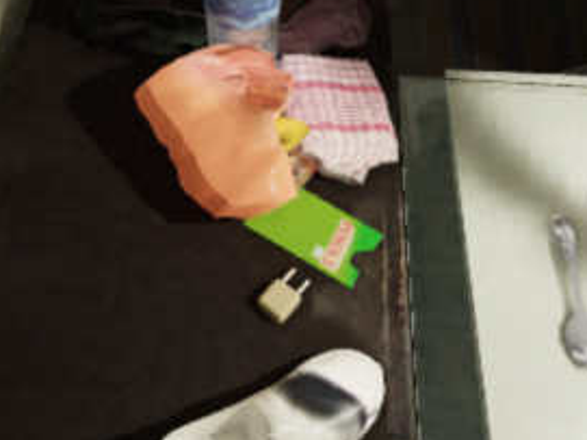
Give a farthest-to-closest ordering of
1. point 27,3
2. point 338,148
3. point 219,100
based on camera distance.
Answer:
point 27,3 > point 338,148 > point 219,100

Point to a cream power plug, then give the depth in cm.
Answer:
(271, 304), 64.9 cm

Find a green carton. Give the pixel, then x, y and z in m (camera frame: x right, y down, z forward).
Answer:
[330,248], at (0.038, 0.029, 0.696)

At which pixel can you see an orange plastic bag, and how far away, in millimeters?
(254, 154), 659 millimeters

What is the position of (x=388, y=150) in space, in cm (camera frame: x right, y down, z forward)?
(10.9, -8.1, 75.1)

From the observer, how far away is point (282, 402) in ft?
1.86

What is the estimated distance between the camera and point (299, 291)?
2.170 ft

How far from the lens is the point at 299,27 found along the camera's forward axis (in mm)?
822

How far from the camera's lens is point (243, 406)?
22.38 inches

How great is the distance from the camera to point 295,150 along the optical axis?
2.319 ft

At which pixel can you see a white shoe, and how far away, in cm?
(325,415), 57.7 cm

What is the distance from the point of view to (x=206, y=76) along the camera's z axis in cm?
68.2

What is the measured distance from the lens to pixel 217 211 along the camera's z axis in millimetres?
657

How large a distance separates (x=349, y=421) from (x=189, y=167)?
0.29 metres

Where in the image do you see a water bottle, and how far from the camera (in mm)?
(232, 3), 649 mm

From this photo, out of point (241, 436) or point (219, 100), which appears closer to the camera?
point (241, 436)

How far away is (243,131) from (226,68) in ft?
0.26

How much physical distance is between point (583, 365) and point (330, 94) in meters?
0.40

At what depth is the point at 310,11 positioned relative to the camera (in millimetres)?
817

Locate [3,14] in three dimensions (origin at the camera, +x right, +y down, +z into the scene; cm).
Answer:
(-41.8, -29.6, 89.2)

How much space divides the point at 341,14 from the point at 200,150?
29.8 cm

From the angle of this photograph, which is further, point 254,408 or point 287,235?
point 287,235
